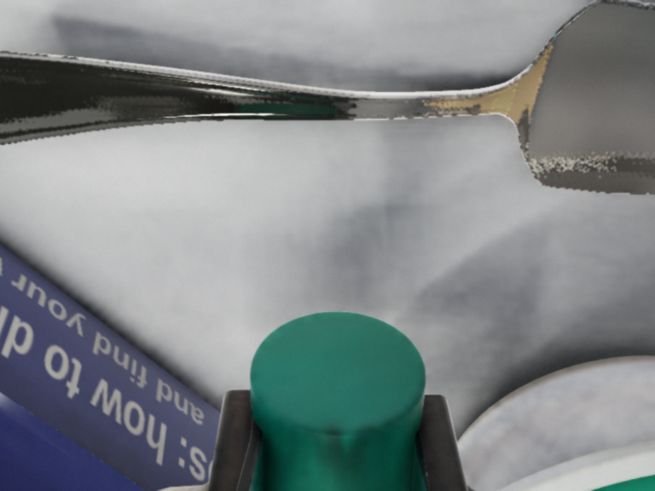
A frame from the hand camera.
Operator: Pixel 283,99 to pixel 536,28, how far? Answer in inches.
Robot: 2 inches or so.
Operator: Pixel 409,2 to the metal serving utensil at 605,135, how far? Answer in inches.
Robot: 2 inches or so.
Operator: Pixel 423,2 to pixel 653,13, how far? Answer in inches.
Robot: 2 inches or so.
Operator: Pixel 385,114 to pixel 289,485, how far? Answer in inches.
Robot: 3 inches or so.
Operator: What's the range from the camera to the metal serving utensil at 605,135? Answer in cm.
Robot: I'd estimate 21 centimeters.
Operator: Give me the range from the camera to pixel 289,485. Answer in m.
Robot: 0.16 meters or so.
